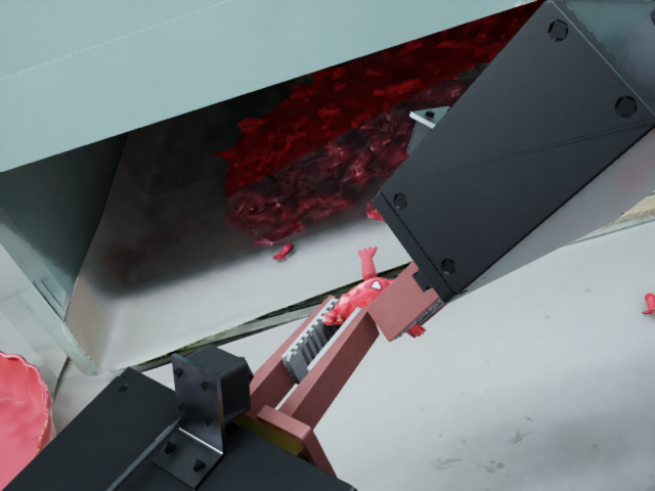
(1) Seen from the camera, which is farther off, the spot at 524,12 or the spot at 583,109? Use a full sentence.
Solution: Of the spot at 524,12 and the spot at 583,109, the camera is farther from the spot at 524,12.
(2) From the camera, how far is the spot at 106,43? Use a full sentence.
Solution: In this image, the depth of the spot at 106,43 is roughly 18.0 in.
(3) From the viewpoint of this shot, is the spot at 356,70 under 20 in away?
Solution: No.
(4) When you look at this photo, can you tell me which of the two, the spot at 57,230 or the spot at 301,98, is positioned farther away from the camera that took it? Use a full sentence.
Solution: Given the spot at 57,230 and the spot at 301,98, the farther one from the lens is the spot at 301,98.
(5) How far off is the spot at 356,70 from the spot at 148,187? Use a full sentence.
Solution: Between the spot at 148,187 and the spot at 356,70, the distance is 10.9 in.
